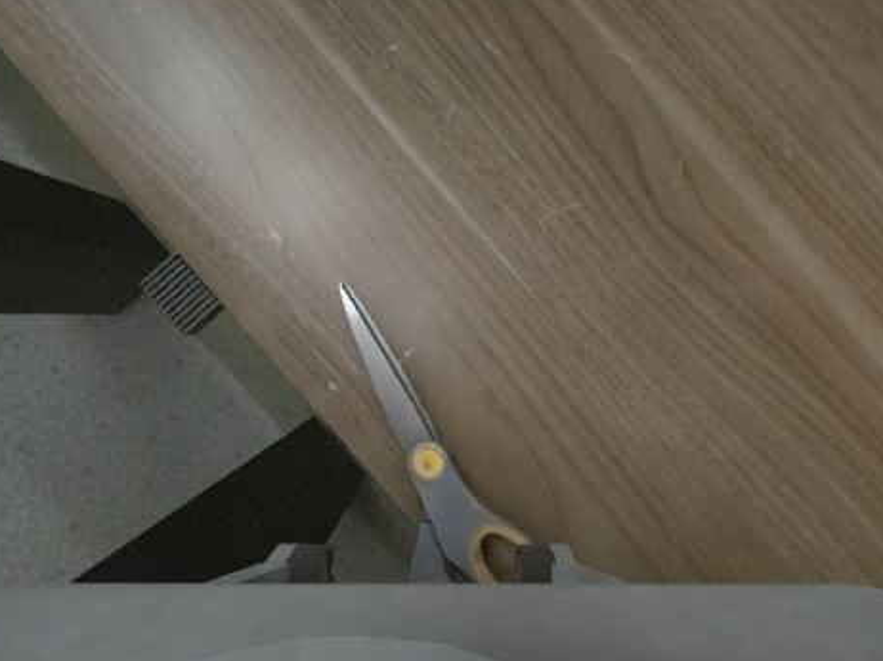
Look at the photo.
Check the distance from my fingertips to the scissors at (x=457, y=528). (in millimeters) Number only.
127
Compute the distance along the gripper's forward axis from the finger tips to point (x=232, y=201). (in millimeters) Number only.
138
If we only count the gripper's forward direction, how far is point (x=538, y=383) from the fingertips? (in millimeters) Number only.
136
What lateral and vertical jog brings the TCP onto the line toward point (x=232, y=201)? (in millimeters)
99 left; 122 up
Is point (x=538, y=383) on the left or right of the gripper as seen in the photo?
right
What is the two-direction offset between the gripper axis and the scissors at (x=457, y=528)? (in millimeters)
8 right; 31 down
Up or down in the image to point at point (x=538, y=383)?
up
